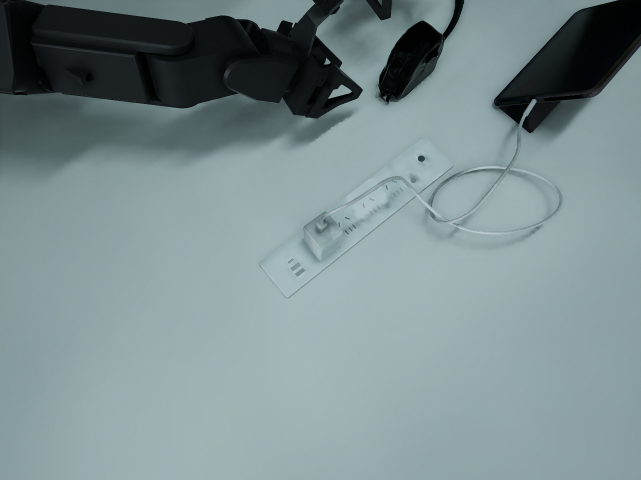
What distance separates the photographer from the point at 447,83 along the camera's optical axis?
26.82 inches

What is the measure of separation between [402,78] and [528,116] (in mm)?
180

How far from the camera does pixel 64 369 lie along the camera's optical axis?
1.786ft

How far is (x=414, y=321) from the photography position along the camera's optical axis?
56.8 centimetres

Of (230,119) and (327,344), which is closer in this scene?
(327,344)

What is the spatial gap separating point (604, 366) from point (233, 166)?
1.726 ft

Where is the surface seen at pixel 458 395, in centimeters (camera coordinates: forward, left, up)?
(54.0, -16.0, -18.1)

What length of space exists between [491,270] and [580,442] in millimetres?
215

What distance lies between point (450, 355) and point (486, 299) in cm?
8.4

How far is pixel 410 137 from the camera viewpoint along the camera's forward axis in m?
0.65

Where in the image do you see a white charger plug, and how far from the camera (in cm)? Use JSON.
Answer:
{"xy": [313, 232], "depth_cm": 54.2}

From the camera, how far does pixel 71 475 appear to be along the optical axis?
508 millimetres

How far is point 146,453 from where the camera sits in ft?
1.69

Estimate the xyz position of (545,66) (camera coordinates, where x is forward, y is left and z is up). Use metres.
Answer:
(0.645, -0.311, 0.240)

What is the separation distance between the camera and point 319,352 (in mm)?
554

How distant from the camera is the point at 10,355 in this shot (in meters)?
0.55

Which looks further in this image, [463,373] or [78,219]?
[78,219]

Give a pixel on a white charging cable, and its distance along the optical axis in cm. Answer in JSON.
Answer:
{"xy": [359, 198], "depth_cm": 49.5}

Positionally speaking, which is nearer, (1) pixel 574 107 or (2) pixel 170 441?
(2) pixel 170 441
